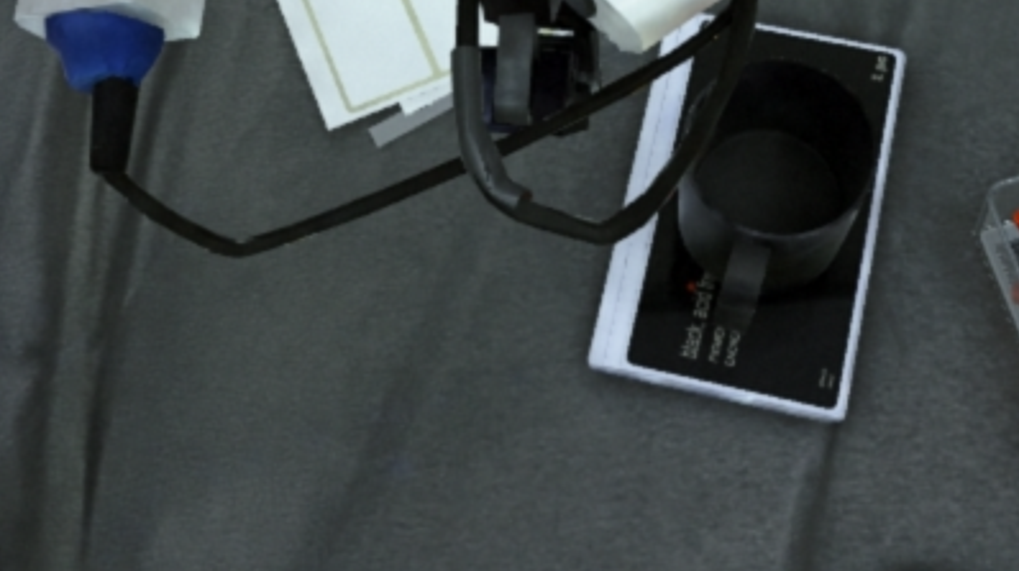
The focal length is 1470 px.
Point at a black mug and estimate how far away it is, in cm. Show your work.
Position in the image: (779, 144)
Edge pixels: (722, 284), (834, 76)
Size in the image = sqrt((834 - 722)**2 + (284 - 76)**2) = 236 px
True size ~ 10.3 cm
Distance from the camera = focal length * true size / size in the image = 1470 * 10.3 / 236 = 64.2 cm
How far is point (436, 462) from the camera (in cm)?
70.8
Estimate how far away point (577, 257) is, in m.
0.738
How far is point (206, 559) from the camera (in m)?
0.701
